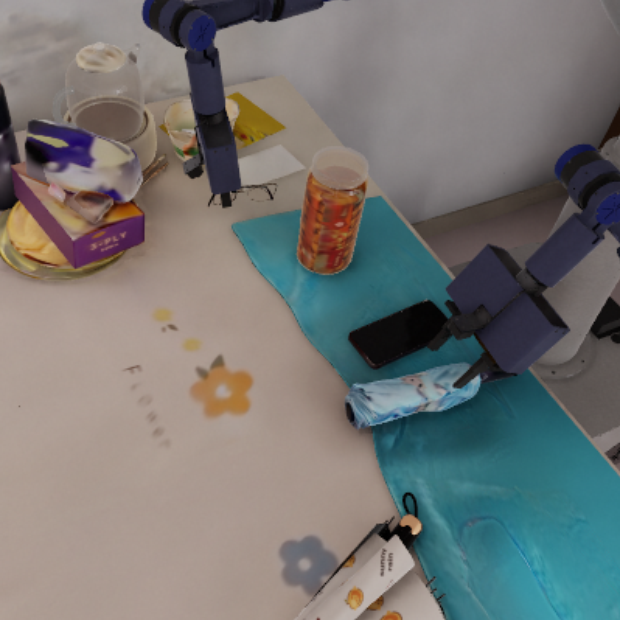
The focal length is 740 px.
Give an estimate of the distance between the purple box @ (112, 230) and the teal cloth @ (516, 466).
72.4 centimeters.
The teal cloth @ (516, 466) — depth?
108.5 centimeters.
How far is the purple box @ (112, 230) from where the picture was taken?
119.1 centimeters.
Depth estimate for the surface at (491, 89), please.
212.3 centimeters.
What's the z-distance of the surface at (76, 381) from the camera?
109.3 centimeters.
What's the spatial distance between the surface at (536, 81) and the surface at (491, 89)?
16.6 centimeters.
